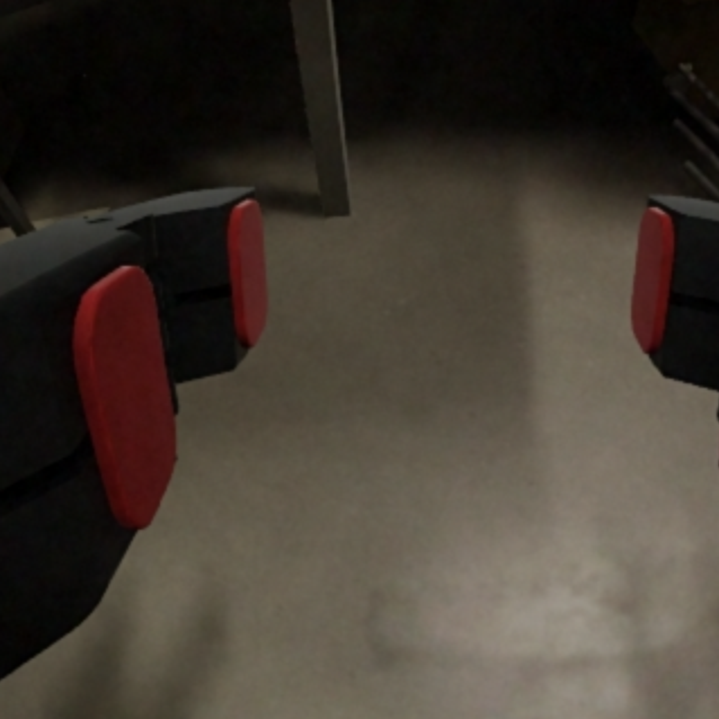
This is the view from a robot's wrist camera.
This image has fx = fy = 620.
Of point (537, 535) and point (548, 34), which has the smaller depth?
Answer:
Point (537, 535) is in front.
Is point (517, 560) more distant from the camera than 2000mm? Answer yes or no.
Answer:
No
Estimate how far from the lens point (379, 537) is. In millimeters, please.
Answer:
Looks like 857mm.
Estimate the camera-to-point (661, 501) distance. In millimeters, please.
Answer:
It's 838mm away.
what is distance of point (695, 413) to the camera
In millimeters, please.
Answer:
It's roughly 899mm from the lens.
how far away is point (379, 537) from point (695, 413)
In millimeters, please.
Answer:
Roughly 541mm in a straight line.
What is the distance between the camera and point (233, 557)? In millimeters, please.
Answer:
I'd say 862mm.
